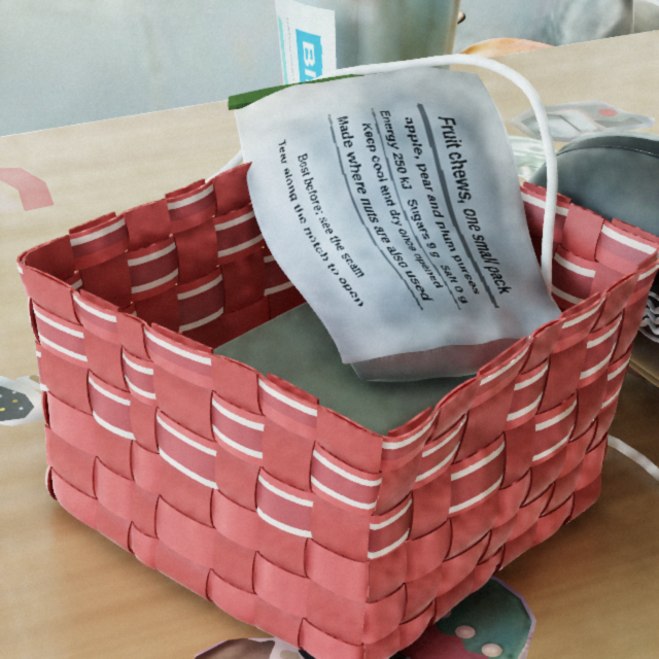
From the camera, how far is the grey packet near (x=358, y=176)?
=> approximately 49.6 cm
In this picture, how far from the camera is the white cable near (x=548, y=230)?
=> approximately 48.4 cm
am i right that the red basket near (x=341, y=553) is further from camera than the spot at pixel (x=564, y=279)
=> no
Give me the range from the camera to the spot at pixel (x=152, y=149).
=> approximately 73.2 cm
